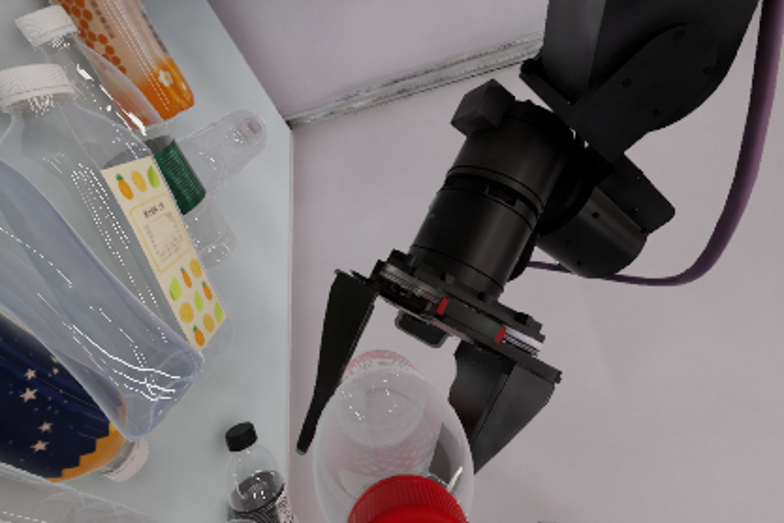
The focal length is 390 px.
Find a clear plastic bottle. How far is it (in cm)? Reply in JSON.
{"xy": [392, 424], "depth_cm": 12.4}
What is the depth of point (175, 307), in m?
0.272
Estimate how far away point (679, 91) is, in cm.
16.5
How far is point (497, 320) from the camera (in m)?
0.178
